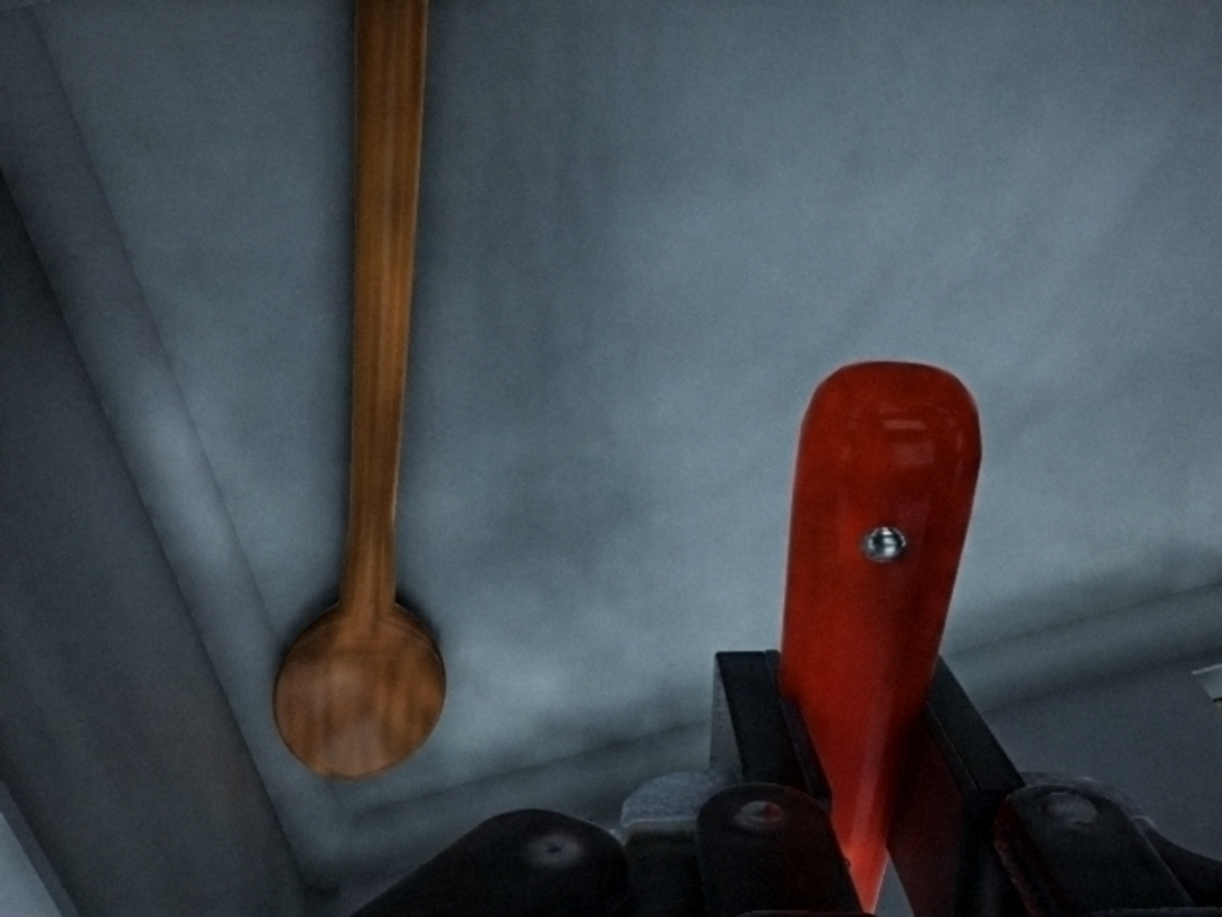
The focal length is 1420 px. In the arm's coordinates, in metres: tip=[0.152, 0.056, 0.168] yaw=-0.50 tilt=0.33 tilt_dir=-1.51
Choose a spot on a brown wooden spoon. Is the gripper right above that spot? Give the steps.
Brown wooden spoon: at (373, 709)
Where the gripper would land: (582, 220)
Offset right in the image ≈ -0.052 m
Offset up in the image ≈ -0.128 m
Image right, in the arm's axes = (cos(yaw), sin(yaw)) = (cos(-0.50), sin(-0.50)) = (0.878, -0.479)
Image up, in the arm's axes = (-sin(yaw), cos(yaw)) = (0.479, 0.878)
Move = offset right × image right + offset up × image up = -0.052 × (0.878, -0.479) + (-0.128) × (0.479, 0.878) = (-0.107, -0.087) m
Goal = tip + move = (0.152, 0.056) + (-0.107, -0.087) = (0.045, -0.031) m
Length of the move = √((-0.107)² + (-0.087)²) = 0.138 m
Lined up (within 0.02 m)? 0.138 ≥ 0.02, so no
